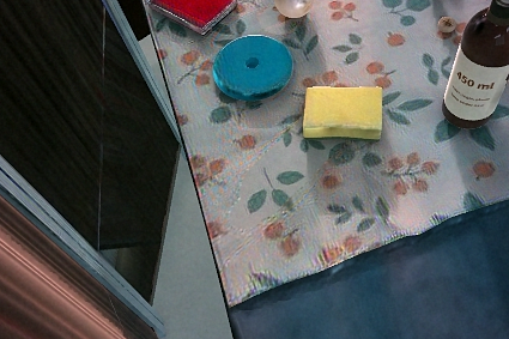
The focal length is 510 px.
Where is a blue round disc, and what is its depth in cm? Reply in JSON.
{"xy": [260, 76], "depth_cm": 73.2}
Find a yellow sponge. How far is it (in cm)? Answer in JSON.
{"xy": [353, 110], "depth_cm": 66.8}
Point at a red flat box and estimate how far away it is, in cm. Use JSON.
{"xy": [200, 10], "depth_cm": 81.2}
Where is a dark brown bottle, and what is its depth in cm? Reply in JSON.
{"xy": [485, 54], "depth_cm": 54.7}
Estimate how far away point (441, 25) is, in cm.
74.5
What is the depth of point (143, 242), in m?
1.19
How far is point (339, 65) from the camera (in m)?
0.74
